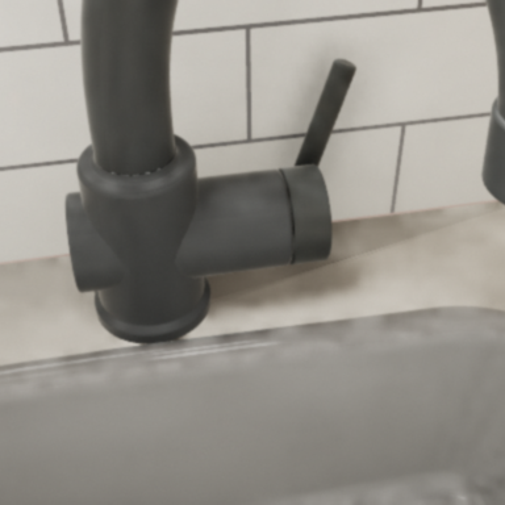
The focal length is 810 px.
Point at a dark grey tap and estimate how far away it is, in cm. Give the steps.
Position in the image: (313, 241)
Opposite edges: (297, 264), (321, 92)
Size in pixels = √((321 − 297)² + (264 − 92)²) = 174 px
Actual size ≈ 4.7 cm
Depth = focal length × actual size ÷ size in pixels = 810 × 4.7 ÷ 174 = 21.9 cm
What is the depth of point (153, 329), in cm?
22.2
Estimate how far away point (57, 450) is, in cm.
22.1
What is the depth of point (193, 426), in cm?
22.5
